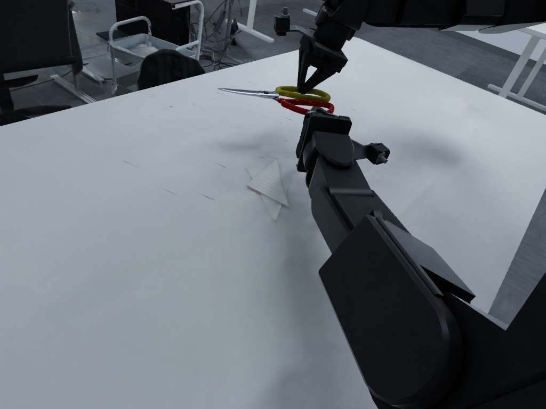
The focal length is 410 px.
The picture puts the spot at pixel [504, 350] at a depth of 24 cm.
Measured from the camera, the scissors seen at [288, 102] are 73 cm away.
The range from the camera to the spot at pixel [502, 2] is 70 cm.
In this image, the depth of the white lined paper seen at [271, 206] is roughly 68 cm.
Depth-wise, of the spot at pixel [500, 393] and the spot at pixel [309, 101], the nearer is the spot at pixel [500, 393].
